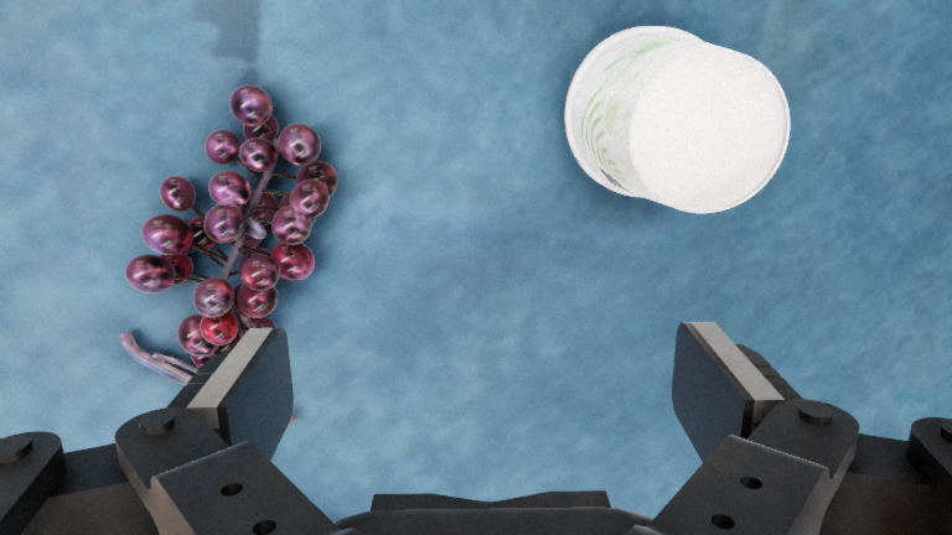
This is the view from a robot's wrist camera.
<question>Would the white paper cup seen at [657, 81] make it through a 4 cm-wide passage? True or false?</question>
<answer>false</answer>
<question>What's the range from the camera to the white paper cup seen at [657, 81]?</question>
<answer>~21.8 cm</answer>
